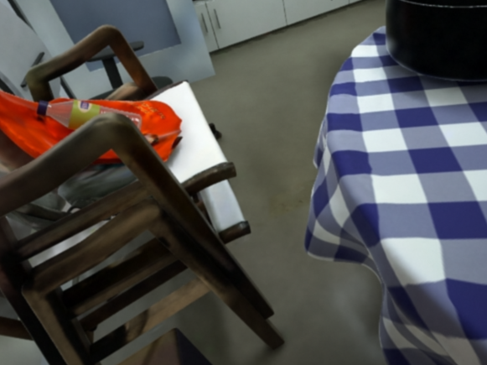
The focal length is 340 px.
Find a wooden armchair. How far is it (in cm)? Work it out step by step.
Position in the image: (85, 320)
Edges: (67, 364), (217, 267)
Size in the image = √((217 - 67)² + (364 - 267)²) = 179 px
Actual size ≈ 33.9 cm
Depth = focal length × actual size / size in the image = 340 × 33.9 / 179 = 64.4 cm
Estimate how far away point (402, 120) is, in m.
0.422
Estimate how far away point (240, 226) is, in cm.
71.7
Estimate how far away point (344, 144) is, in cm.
40.6
